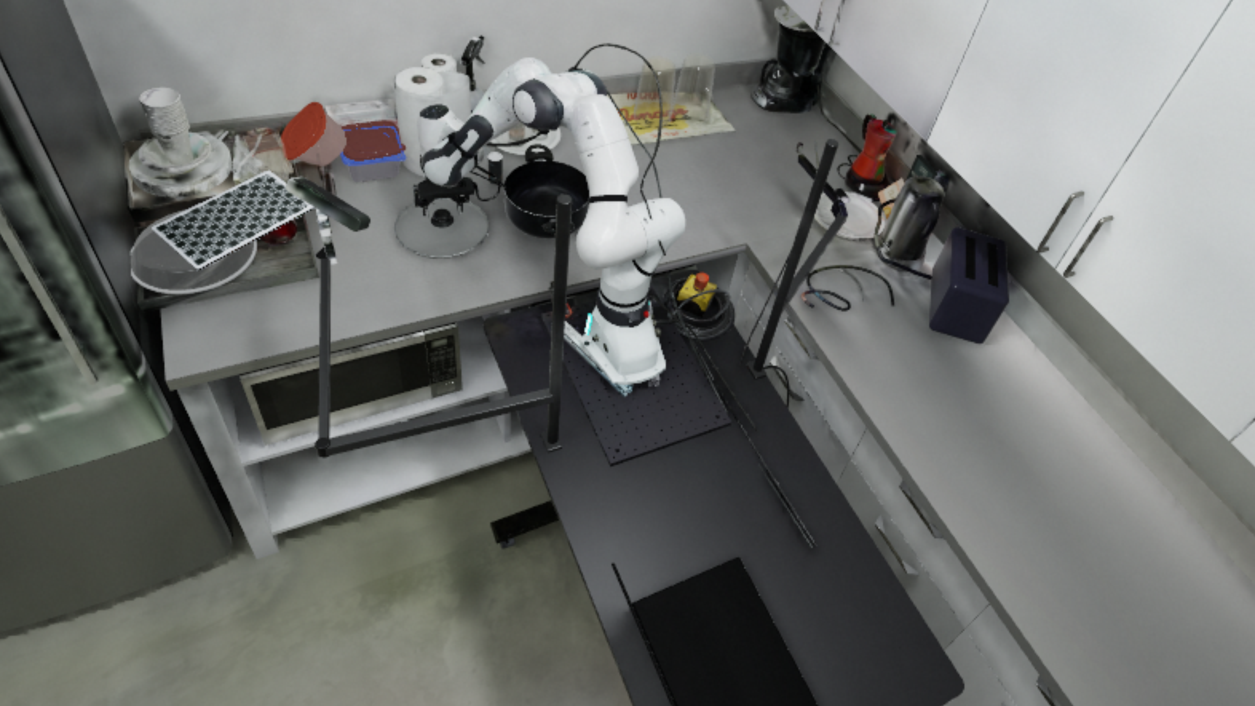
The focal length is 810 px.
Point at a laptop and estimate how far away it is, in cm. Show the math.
Location: (735, 670)
Opposite edges: (659, 678), (773, 621)
Size in pixels = sqrt((773 - 659)**2 + (678 - 621)**2) = 127 px
True size ~ 24.3 cm
Distance from the camera = focal length * true size / size in pixels = 810 * 24.3 / 127 = 155.0 cm
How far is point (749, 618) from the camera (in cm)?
156.6
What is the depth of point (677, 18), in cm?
272.3
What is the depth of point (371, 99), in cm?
240.6
